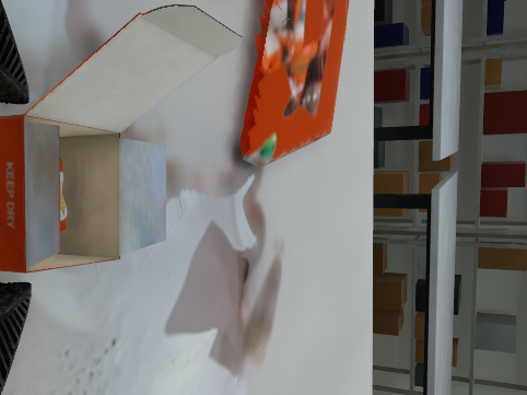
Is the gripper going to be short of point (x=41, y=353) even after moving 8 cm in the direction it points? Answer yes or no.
No.

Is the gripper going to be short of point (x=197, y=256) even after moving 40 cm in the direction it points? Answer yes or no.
No.

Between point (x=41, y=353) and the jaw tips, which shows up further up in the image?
The jaw tips.

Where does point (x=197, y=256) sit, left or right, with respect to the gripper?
right

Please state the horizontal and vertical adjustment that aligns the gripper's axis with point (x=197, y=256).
Right by 3.7 cm, down by 4.0 cm.

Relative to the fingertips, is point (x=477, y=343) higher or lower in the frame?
Lower.

